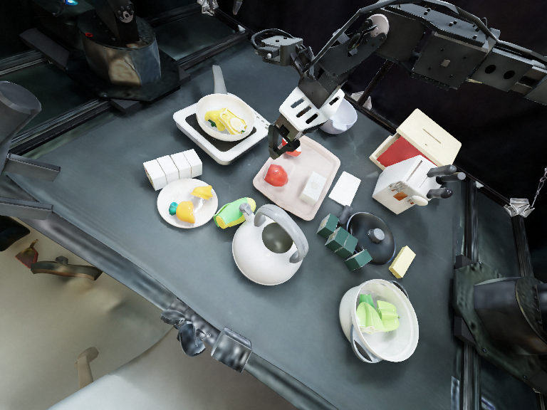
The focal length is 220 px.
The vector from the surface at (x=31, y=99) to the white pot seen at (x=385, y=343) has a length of 0.53m.
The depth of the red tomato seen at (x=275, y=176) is 0.46m.
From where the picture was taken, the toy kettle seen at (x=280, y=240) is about 0.42m away.
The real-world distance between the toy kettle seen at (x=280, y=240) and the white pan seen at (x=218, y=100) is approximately 0.33m.
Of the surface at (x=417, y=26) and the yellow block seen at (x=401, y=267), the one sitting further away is the yellow block seen at (x=401, y=267).
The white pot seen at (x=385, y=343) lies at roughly 0.38m from the camera.
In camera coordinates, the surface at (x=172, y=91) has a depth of 0.49m.
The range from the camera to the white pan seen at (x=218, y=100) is 0.48m.
